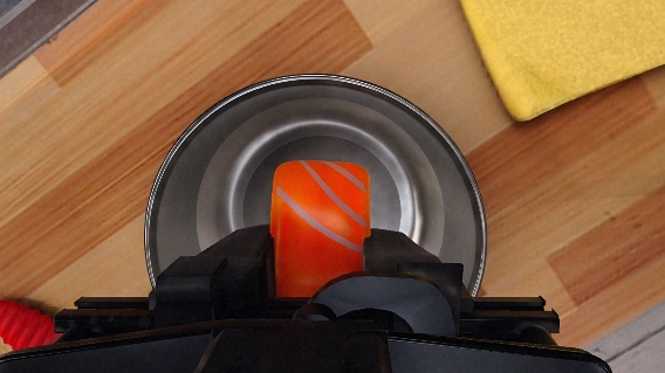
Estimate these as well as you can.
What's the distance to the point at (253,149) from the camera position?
approx. 0.199 m
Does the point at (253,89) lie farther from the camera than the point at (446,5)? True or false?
false
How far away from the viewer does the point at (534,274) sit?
approx. 0.209 m
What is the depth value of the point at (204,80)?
approx. 0.196 m
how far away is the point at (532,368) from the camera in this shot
approx. 0.074 m
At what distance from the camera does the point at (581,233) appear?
approx. 0.205 m
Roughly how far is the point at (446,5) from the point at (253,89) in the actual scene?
approx. 0.090 m
